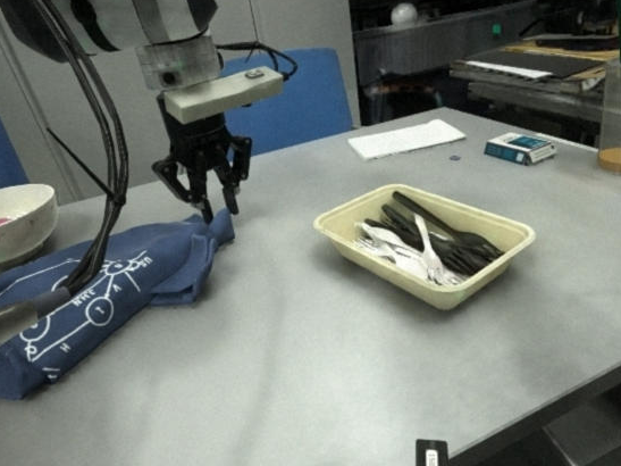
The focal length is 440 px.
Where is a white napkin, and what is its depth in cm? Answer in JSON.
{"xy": [427, 138], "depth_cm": 89.5}
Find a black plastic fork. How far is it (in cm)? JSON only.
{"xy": [443, 248], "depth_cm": 49.8}
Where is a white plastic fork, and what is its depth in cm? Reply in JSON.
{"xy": [427, 257], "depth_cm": 49.6}
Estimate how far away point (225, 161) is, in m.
0.588
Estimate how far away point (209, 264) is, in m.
0.496
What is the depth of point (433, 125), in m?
0.956
